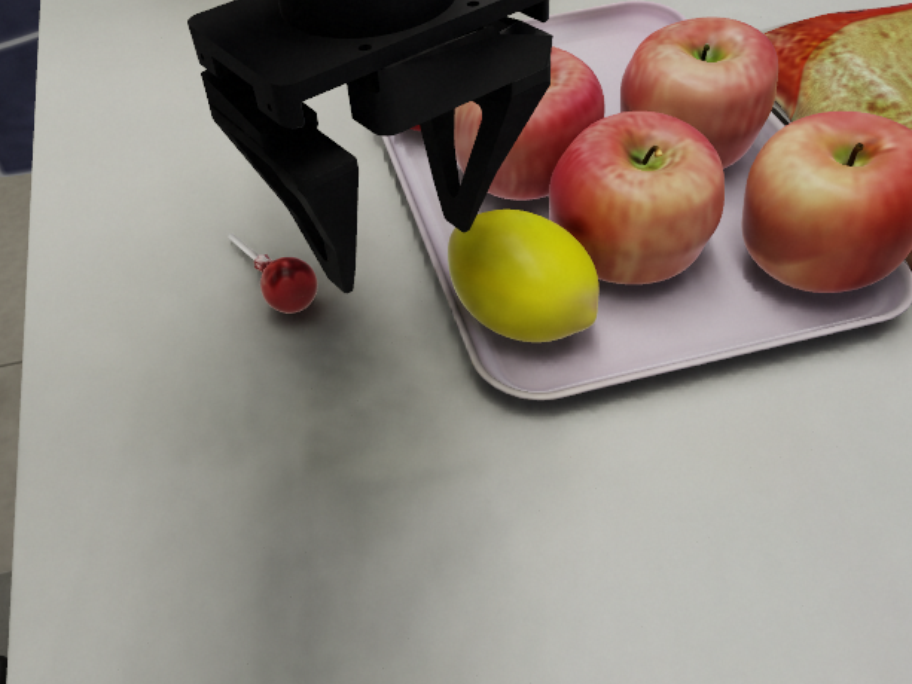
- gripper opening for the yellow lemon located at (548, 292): 6.5cm
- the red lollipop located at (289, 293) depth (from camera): 40.3cm
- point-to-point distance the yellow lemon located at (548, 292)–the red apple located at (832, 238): 12.5cm
